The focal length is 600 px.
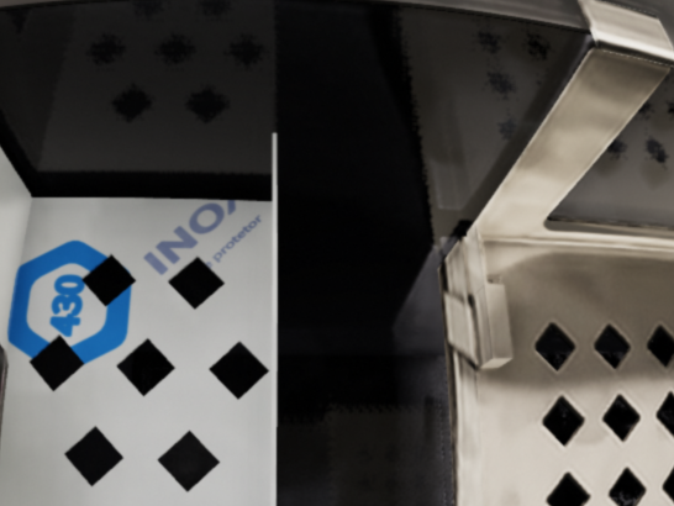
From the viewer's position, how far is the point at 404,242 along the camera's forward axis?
255 mm

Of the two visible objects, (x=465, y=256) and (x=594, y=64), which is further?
(x=465, y=256)

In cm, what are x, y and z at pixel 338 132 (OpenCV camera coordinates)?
(0.1, -3.7, 18.2)

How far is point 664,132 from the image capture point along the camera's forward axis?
0.18 meters

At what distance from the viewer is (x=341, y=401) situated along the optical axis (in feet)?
1.33

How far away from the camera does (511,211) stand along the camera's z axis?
8.65 inches

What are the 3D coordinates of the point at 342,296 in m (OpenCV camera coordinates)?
(0.003, 0.023, 0.312)

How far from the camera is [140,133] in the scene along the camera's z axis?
0.574 feet

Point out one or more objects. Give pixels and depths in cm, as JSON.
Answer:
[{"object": "white perforated metal panel", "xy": [67, 237], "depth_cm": 18.8}]

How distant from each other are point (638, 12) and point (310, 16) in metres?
0.09

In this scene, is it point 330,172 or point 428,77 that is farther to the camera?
point 330,172

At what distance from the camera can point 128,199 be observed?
198mm

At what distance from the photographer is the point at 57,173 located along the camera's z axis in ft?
0.62

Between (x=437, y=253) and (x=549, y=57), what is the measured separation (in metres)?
0.13

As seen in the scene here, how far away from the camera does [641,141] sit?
0.19 m

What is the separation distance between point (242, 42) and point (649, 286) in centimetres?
20.4

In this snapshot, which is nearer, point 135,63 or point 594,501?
point 135,63

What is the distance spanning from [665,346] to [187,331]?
1.232 ft
